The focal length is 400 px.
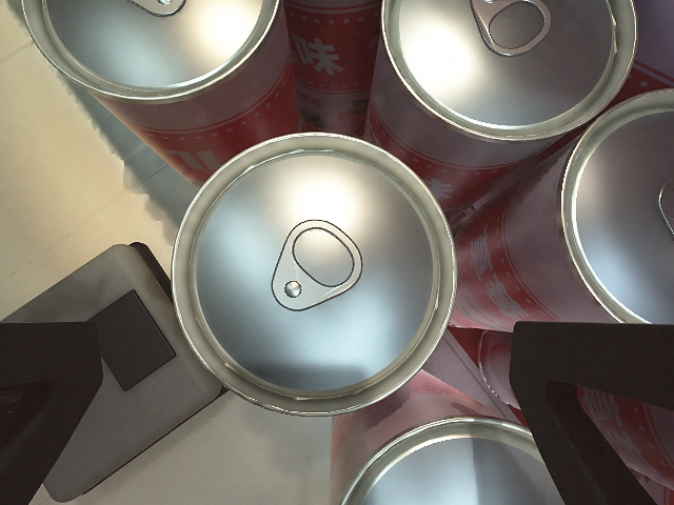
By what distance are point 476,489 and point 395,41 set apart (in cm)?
13.4

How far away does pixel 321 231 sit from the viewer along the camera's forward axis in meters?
0.114

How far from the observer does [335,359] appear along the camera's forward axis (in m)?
0.111

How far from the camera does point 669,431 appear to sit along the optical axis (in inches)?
5.48

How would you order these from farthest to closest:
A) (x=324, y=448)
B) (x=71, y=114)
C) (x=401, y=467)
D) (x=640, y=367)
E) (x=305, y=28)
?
(x=71, y=114), (x=324, y=448), (x=305, y=28), (x=401, y=467), (x=640, y=367)

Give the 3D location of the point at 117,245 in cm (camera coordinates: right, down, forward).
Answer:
(-56.3, -1.8, 103.2)

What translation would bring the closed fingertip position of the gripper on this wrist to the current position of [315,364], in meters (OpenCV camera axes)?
(0.001, 0.009, 0.023)

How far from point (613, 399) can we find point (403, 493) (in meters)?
0.114

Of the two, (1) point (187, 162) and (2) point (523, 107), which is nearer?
(2) point (523, 107)

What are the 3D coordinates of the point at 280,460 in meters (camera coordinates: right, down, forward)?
(-0.160, 0.590, 1.141)

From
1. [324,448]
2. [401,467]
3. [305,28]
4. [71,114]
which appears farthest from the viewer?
[71,114]

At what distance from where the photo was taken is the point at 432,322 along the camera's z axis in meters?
0.116

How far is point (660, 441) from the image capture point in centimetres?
14.4

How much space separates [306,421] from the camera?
3.786ft

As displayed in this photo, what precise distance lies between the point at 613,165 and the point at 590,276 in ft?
0.112

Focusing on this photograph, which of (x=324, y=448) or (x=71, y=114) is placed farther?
(x=71, y=114)

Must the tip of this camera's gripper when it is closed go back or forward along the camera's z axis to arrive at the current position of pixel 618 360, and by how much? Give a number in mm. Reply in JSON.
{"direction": "back", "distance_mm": 32}

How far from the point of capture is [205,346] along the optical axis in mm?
112

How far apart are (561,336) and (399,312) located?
50 millimetres

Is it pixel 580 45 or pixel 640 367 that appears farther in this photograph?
pixel 580 45

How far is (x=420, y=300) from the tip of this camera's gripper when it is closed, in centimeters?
4.2

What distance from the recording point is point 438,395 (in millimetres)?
145

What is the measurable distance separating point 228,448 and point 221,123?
1199 millimetres

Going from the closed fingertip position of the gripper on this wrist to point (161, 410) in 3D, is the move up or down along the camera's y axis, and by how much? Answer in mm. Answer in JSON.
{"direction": "down", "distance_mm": 359}

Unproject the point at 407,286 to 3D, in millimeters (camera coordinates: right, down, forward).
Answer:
(20, 10, 114)

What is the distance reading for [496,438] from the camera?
111mm

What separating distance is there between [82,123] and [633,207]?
4.919 ft
